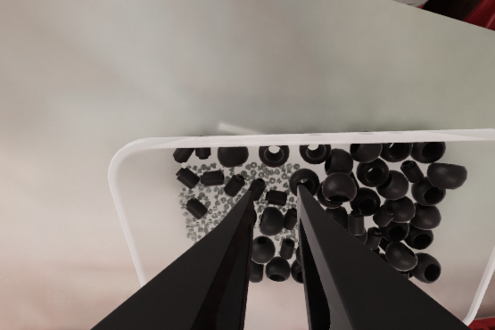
How far across, left or right, is the black ring located at (268, 158) from the jaws? left by 0.4 centimetres
The black ring located at (268, 158): still ahead of the fingertips after they advance 6 centimetres in the direction they face? nope
which way to nudge the arm for the point at (427, 187), left or right right
How far must I push the gripper forward so the fingertips line up with the black cylinder located at (259, 185)? 2.0 centimetres
Is the black cylinder located at (259, 185) on the gripper's line, within 3 centimetres? yep
Which way should the end effector shift to line up with the point at (204, 181), left or right? left
Is the target, the point at (350, 147), left or right of where the fingers are? right
How far must you still advance to be level with the point at (204, 181)? 2.0 centimetres
